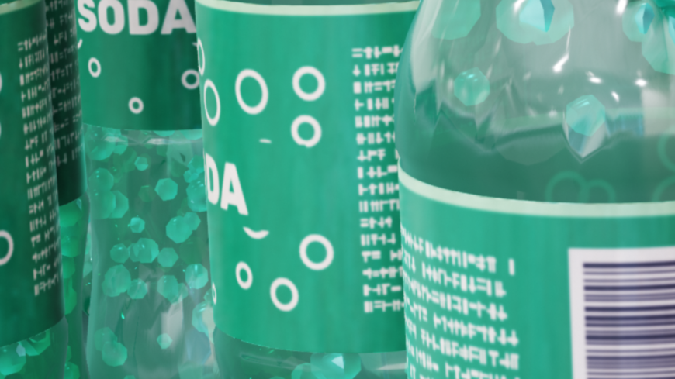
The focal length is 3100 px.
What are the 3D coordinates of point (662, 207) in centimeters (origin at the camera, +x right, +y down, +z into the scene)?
(4.2, 0.2, 40.1)

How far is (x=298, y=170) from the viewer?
58.3 centimetres

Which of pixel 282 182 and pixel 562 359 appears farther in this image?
pixel 282 182

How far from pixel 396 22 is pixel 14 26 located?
7.7 cm

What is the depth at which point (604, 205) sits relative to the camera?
402 mm

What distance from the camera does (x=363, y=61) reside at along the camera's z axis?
1.890 feet

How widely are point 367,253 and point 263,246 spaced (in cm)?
2.1

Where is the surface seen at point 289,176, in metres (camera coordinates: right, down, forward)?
(-0.009, -0.002, 0.584)

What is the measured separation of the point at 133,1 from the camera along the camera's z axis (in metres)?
0.81

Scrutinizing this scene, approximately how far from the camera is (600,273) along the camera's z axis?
1.324 ft

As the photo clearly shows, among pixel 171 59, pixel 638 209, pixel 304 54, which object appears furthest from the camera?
pixel 171 59

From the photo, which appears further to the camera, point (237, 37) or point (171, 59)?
point (171, 59)

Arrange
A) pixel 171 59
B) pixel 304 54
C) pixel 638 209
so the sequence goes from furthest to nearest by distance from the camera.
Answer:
pixel 171 59 → pixel 304 54 → pixel 638 209

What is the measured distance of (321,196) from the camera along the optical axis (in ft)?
1.91

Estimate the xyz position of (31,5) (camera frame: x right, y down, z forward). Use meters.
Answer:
(-0.060, -0.036, 0.605)

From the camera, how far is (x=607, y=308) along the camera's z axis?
0.40m

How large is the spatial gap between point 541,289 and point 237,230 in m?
0.20

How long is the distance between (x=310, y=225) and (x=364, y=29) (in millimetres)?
39

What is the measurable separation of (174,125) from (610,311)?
41.7 cm

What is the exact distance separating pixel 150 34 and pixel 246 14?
0.23m

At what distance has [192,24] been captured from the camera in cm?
80.7

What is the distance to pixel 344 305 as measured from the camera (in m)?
0.59

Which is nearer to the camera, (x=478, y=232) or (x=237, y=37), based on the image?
(x=478, y=232)
